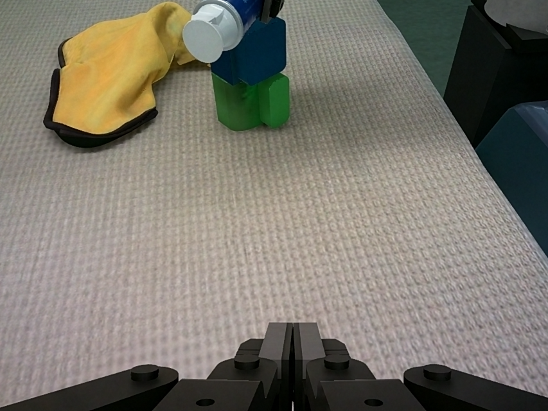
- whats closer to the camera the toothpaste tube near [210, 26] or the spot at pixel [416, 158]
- The toothpaste tube near [210, 26].
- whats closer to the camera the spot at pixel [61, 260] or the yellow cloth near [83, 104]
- The spot at pixel [61, 260].
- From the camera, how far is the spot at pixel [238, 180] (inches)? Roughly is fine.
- 19 in.
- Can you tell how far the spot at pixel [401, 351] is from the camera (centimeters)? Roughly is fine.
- 36 cm.
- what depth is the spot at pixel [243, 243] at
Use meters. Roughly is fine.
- 0.43 m.
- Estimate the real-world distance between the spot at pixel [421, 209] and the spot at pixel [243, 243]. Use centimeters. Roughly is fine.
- 17 cm.
